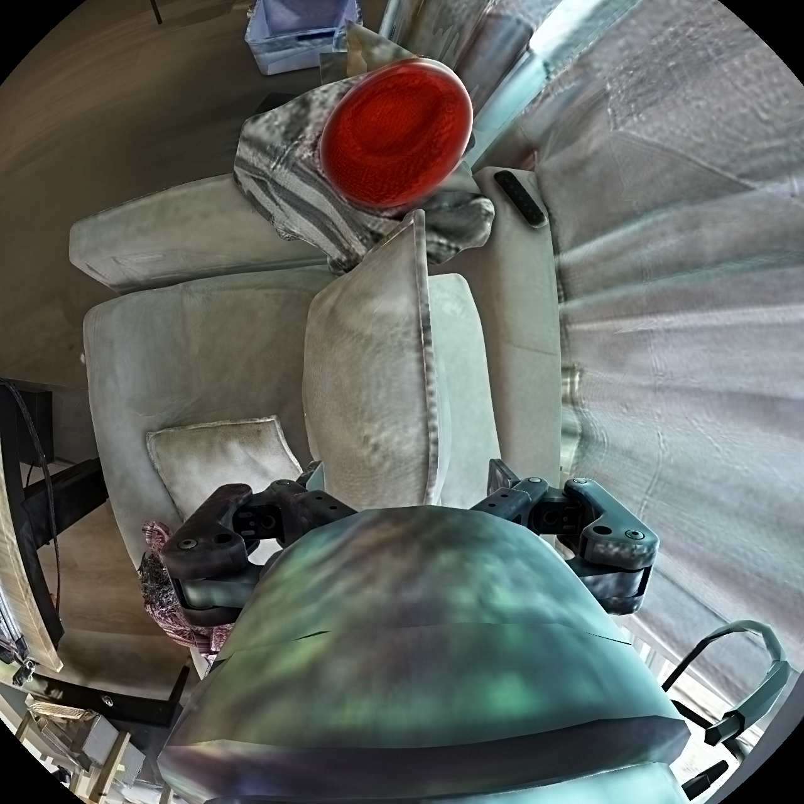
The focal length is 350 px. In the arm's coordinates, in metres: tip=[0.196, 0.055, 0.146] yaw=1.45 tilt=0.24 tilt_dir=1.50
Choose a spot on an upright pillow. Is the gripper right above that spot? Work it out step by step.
Upright pillow: at (389, 346)
Spot straight below the gripper: (385, 447)
Gap right in the image ≈ 0.001 m
Gap up in the image ≈ 0.072 m
Image right, in the arm's axes = (cos(yaw), sin(yaw)) = (cos(1.45), sin(1.45)) = (0.121, 0.993)
Image up, in the arm's axes = (-sin(yaw), cos(yaw)) = (-0.993, 0.121)
Move = gap right * image right + gap up * image up = 0.001 * (0.121, 0.993) + 0.072 * (-0.993, 0.121) = (-0.071, 0.010) m
Target = tip + move = (0.196, 0.055) + (-0.071, 0.010) = (0.125, 0.065) m
Distance to move = sqrt((-0.071)^2 + 0.010^2) = 0.072 m
Lined up (within 0.02 m)? 0.072 >= 0.02, so no
